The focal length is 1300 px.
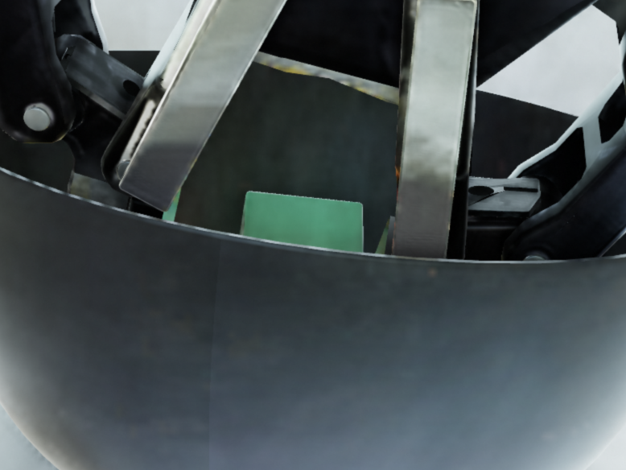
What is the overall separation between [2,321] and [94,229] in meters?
0.036

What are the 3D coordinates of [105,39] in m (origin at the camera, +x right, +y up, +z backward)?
(-0.039, 0.037, -0.249)

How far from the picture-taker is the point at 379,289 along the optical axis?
21.0cm

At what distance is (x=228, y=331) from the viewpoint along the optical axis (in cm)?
21.5

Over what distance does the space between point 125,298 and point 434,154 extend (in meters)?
0.057

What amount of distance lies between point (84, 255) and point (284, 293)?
0.116ft

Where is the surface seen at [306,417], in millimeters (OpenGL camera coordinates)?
(-1, -31, -221)

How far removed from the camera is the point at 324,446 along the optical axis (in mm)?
224

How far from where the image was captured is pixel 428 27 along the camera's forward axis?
20.2cm

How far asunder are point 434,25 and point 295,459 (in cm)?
7.9

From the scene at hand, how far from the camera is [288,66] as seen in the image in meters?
0.221

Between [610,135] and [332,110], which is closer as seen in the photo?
[610,135]

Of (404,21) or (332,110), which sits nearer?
(404,21)

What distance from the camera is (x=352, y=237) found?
340 millimetres

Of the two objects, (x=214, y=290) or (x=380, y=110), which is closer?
(x=214, y=290)

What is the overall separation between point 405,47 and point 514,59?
2.1 centimetres

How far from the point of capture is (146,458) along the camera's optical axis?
0.236m

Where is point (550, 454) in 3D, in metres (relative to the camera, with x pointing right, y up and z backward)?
(0.045, -0.041, -0.243)

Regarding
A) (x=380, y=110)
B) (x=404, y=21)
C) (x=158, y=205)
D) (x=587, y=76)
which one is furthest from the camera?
(x=587, y=76)

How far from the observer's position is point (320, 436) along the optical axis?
22.3 centimetres

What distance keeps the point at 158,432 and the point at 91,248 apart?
0.036m

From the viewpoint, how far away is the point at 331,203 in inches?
13.62

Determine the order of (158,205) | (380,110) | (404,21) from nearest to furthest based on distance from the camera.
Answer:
(404,21), (158,205), (380,110)
